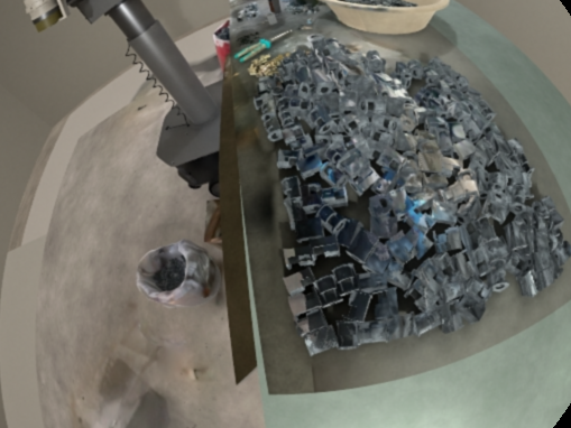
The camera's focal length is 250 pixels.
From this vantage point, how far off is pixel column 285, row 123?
42.8 cm

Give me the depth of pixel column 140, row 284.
101.5 cm

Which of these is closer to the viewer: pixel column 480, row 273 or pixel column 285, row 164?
pixel column 480, row 273

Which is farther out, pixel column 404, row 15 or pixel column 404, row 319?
pixel column 404, row 15

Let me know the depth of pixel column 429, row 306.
26.0 cm

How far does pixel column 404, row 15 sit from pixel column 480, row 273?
59.4 cm

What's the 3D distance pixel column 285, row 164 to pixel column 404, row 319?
29.2 cm

